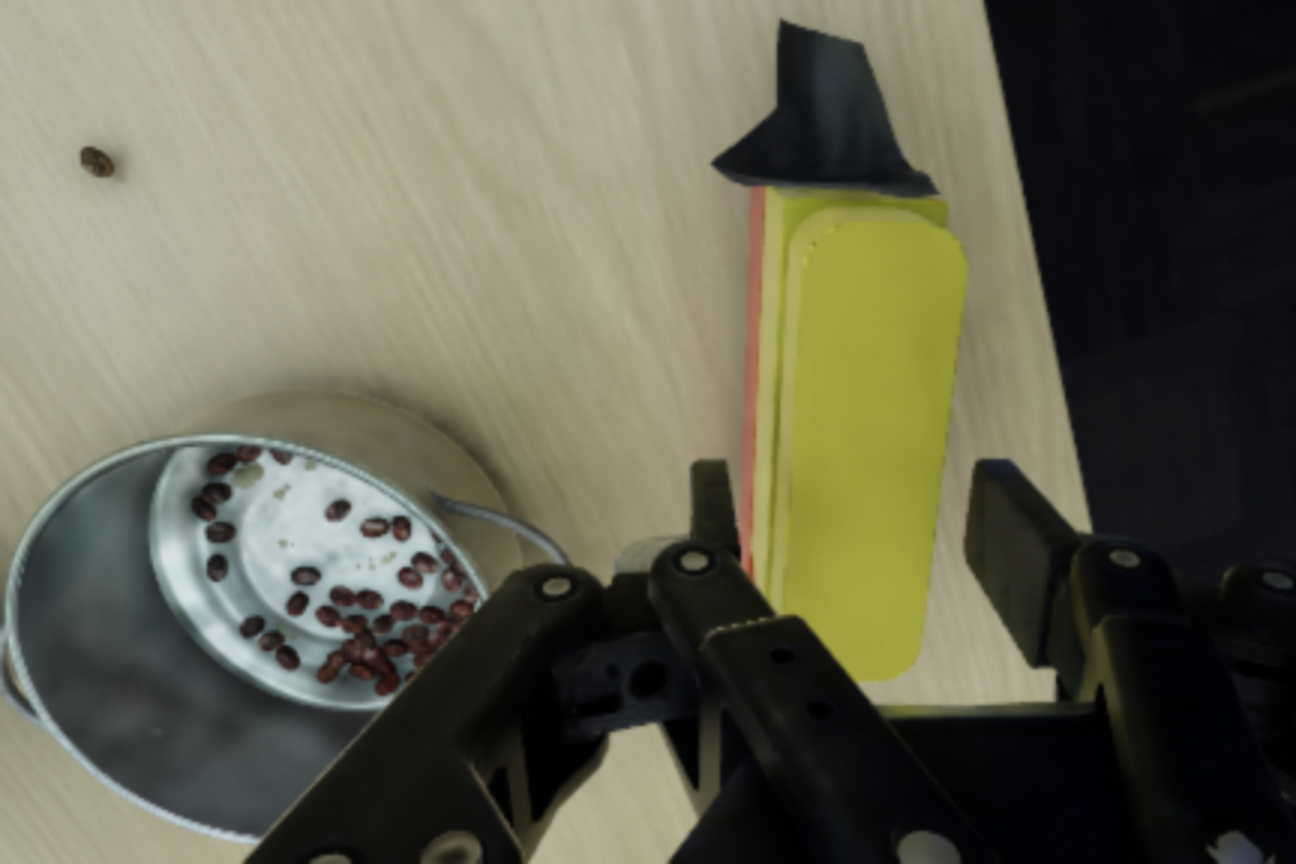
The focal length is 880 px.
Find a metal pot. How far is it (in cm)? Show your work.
Location: (118, 664)
Edges: (63, 746), (428, 426)
Span in the image = √((428 - 63)² + (746 - 426)²) = 485 px
Real span ≈ 12.3 cm
Depth = focal length × real span / span in the image = 880 × 12.3 / 485 = 22.3 cm
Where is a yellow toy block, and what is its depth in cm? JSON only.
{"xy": [829, 205], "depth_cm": 16.4}
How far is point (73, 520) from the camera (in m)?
0.22
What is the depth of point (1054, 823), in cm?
8.0
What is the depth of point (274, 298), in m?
0.24
